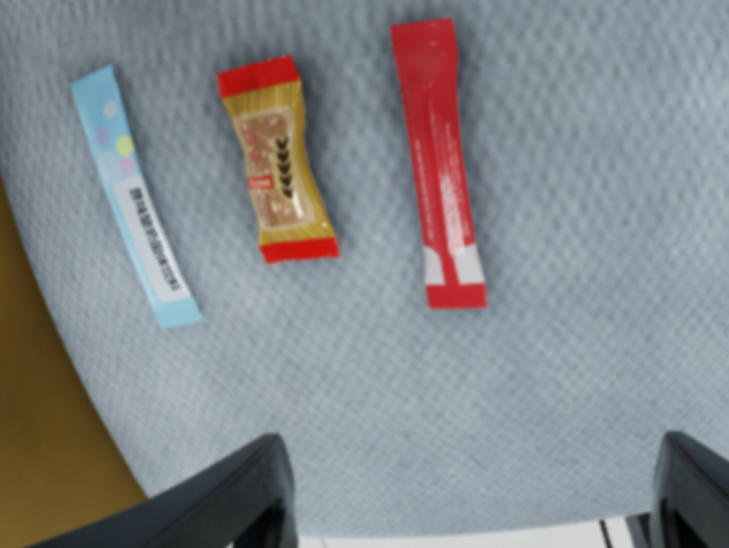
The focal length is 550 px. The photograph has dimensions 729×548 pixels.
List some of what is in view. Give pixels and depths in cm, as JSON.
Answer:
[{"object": "light blue stick sachet", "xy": [150, 260], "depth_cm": 20.6}, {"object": "red ended gold packet", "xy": [271, 134], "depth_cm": 17.0}, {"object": "red stick sachet", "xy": [461, 267], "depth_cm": 18.3}]

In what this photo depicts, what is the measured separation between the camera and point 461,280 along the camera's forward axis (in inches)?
7.36

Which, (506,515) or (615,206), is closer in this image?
(615,206)

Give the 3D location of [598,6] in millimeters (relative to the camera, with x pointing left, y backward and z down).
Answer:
(-72, -148, -85)

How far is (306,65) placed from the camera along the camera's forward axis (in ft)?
0.563

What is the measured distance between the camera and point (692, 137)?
15.9cm

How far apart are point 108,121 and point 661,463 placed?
0.199 meters

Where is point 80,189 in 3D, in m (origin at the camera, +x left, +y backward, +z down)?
(0.118, -0.205, -0.030)

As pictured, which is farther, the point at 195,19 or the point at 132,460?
the point at 132,460

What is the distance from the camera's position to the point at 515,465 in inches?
8.99

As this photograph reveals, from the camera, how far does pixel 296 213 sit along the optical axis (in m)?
0.180

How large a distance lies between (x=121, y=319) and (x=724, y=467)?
0.226m

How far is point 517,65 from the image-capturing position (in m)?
0.162

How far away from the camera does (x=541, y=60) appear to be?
0.160 meters

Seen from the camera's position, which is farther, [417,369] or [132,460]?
[132,460]

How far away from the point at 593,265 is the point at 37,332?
0.237m

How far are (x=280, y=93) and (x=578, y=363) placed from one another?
0.147m

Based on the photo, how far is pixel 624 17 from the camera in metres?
0.148
